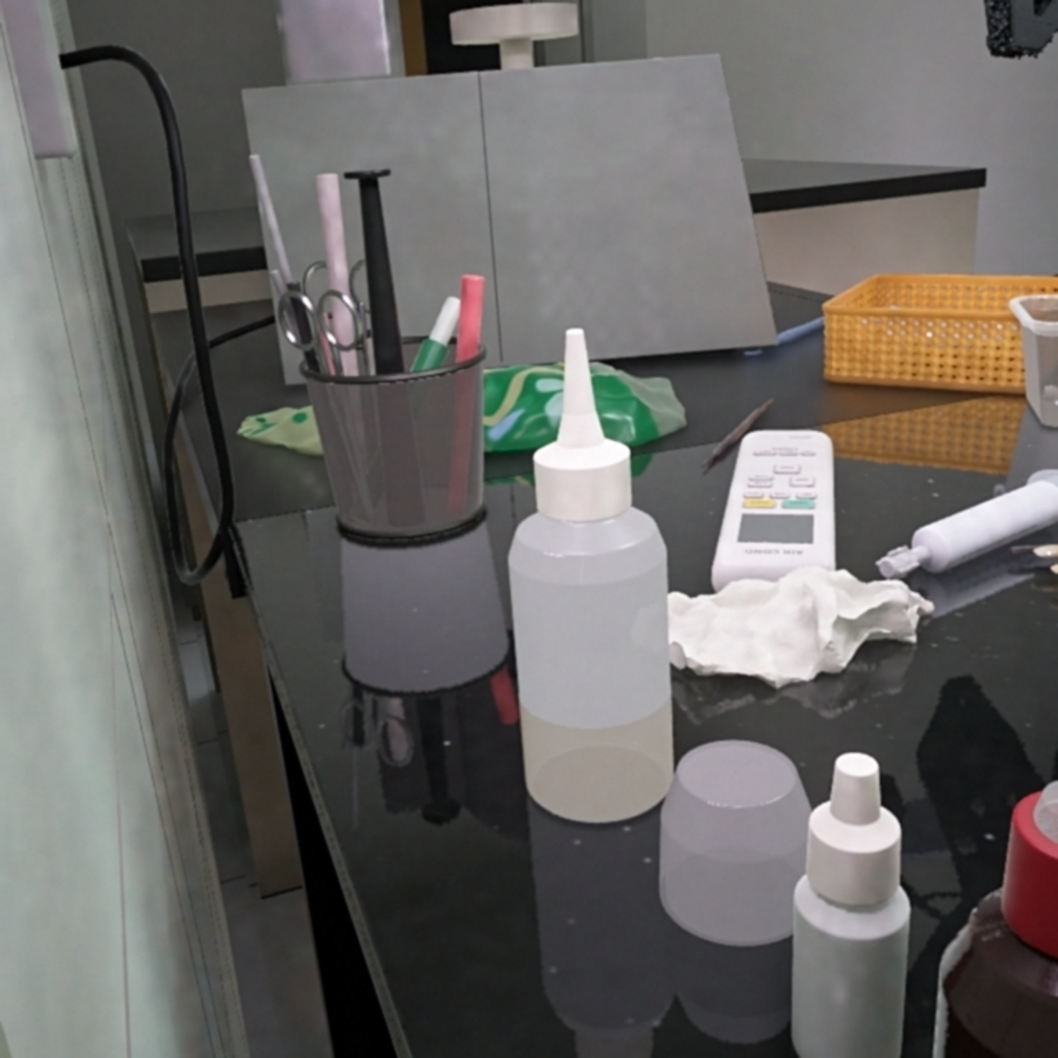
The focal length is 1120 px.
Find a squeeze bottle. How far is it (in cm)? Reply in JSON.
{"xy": [602, 690], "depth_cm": 28.3}
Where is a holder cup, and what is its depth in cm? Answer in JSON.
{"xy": [364, 424], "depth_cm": 48.2}
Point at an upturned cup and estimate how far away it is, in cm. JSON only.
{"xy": [758, 869], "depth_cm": 24.6}
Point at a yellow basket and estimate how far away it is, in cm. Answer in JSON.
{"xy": [847, 356], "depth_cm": 70.0}
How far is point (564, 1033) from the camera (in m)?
0.23
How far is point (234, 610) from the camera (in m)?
1.32
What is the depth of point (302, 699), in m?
0.37
